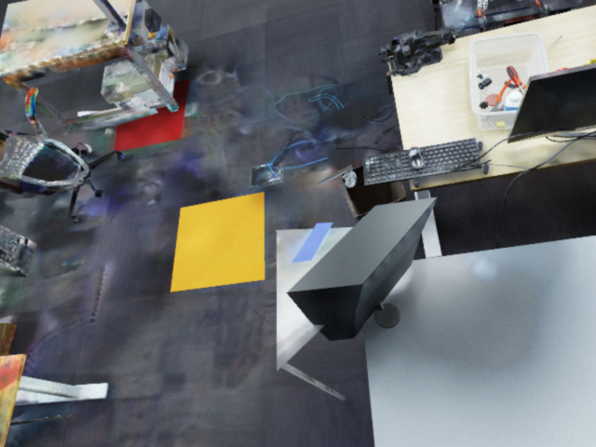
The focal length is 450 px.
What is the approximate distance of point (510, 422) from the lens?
134.4cm

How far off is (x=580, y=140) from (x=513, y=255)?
0.533 metres

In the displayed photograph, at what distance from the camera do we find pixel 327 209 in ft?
9.093

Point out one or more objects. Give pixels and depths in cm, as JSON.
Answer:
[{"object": "black monitor", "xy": [549, 107], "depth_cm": 138.5}, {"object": "clear container", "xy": [484, 51], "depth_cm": 187.3}, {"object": "black keyboard", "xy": [386, 168], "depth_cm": 178.9}]

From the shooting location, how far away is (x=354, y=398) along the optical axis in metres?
2.244

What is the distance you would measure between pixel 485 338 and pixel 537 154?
738mm

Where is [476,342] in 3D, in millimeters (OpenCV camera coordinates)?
(585, 389, 1470)

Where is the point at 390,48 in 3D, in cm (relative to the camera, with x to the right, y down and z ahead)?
(40.9, -76.8, 197.7)

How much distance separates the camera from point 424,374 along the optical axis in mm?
1471

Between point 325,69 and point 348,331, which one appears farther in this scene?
point 325,69

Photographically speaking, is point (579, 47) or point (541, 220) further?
point (541, 220)

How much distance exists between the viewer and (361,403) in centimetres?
222.3

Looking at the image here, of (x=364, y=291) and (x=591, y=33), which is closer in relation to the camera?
(x=364, y=291)

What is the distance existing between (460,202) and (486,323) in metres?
1.186

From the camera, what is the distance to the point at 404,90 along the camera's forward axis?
2009mm

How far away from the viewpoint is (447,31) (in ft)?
6.328

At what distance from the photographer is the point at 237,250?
2.828 m

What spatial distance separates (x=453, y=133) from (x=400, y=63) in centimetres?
43.9
